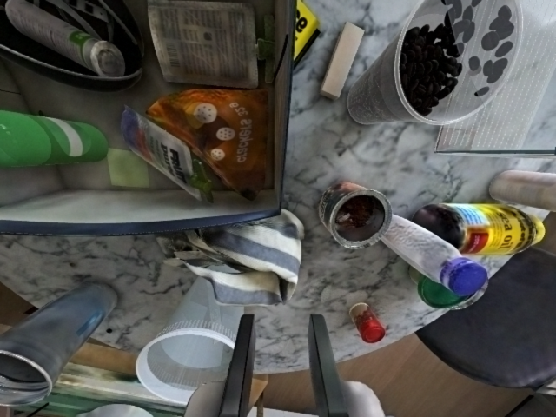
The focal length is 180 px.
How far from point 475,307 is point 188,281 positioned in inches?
31.00

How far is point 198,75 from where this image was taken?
20.5cm

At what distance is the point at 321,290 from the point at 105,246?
386mm

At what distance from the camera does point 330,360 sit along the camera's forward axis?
71 millimetres

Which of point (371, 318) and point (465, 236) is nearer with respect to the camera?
point (465, 236)

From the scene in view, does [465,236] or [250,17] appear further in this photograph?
[465,236]

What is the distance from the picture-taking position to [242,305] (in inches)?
9.30

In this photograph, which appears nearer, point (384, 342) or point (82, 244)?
point (82, 244)

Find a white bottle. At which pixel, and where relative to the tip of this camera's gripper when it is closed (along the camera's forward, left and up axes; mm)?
[428,250], offset (113, -176, 14)

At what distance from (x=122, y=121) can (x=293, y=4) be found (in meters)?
0.204

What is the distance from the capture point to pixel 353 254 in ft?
1.077

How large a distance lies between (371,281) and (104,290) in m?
0.481

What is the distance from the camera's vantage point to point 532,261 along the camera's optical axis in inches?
19.03

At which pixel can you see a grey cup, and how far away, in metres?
[51,327], 0.228 metres

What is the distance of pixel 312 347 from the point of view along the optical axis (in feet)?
0.272

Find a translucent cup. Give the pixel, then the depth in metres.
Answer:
[482, 62], 0.136 metres

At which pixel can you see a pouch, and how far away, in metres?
[195, 32], 0.188 metres

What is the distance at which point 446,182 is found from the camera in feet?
0.975

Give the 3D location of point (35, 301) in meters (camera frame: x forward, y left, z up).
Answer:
(0.312, 0.427, -0.164)

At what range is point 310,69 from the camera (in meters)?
0.234

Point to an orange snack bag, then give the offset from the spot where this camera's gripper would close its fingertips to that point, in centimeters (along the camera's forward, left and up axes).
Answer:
[230,135], offset (9.1, 5.2, 14.0)

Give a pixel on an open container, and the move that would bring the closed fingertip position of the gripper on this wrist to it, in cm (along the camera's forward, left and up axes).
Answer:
[372,236], offset (15.5, -13.2, 2.4)

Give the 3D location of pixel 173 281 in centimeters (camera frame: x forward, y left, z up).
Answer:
(31.8, 18.8, -13.0)
